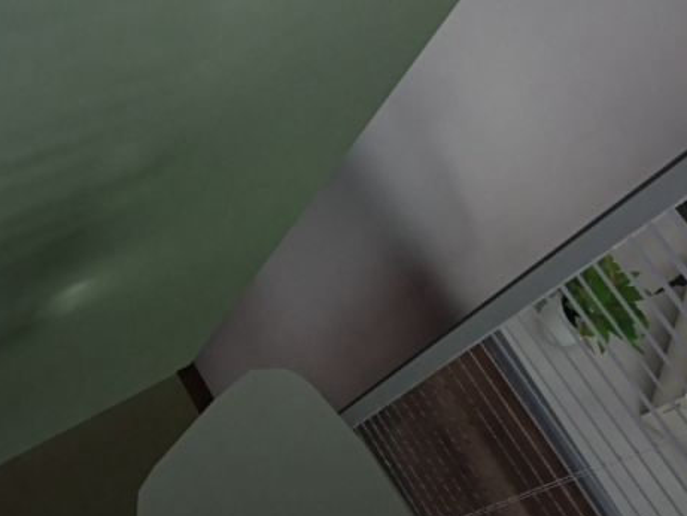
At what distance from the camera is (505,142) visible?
0.812 meters

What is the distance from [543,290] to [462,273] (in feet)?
0.654

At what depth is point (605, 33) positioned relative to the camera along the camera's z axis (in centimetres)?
68.6

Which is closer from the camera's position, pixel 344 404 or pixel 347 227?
pixel 347 227

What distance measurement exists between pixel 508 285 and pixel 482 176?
0.113m

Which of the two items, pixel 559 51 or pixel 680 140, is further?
pixel 559 51

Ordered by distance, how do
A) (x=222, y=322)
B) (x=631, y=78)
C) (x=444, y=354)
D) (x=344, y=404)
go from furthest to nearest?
1. (x=222, y=322)
2. (x=344, y=404)
3. (x=444, y=354)
4. (x=631, y=78)

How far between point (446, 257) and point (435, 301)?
0.217 ft

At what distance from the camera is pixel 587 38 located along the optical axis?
0.700m

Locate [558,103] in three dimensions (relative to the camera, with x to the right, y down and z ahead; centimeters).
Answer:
(18.3, -13.1, 74.9)

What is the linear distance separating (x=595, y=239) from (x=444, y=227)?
266 mm

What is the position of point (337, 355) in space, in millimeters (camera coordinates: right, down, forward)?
(-8, 130, 1196)

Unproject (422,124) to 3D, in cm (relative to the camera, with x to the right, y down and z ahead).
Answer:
(8.0, -13.5, 88.9)

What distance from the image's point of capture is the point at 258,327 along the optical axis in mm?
1348

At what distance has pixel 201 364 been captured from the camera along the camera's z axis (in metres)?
1.576

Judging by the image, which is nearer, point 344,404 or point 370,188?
point 370,188

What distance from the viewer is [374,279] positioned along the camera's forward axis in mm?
1060

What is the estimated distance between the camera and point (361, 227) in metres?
1.040

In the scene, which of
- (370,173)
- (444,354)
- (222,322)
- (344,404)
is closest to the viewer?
(444,354)

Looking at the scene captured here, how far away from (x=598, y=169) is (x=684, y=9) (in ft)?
0.517

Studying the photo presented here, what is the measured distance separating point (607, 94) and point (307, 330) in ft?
2.070

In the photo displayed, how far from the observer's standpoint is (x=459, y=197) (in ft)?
2.917

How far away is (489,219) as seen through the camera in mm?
869
